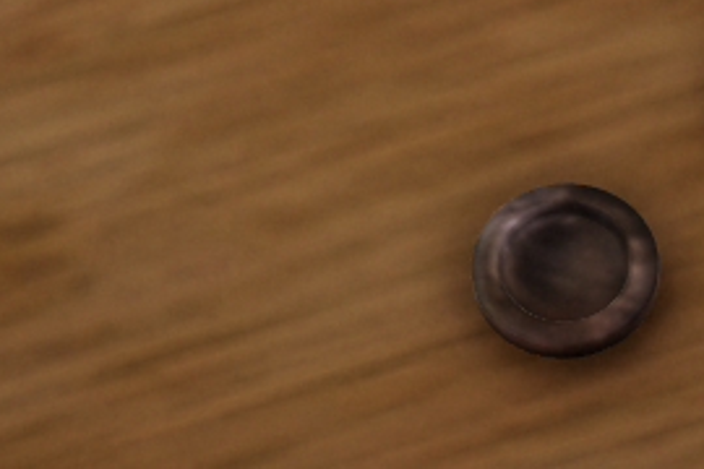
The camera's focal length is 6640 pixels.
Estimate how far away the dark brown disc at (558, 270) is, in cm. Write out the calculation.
Physical size ≈ 2.7 cm
Endpoints: (472, 270), (659, 270)
Size in the image = 659 − 472 = 187 px
Depth = focal length × physical size / size in the image = 6640 × 2.7 / 187 = 95.9 cm
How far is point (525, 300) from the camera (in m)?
0.969
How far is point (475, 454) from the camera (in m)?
0.962
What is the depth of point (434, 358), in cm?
97.1
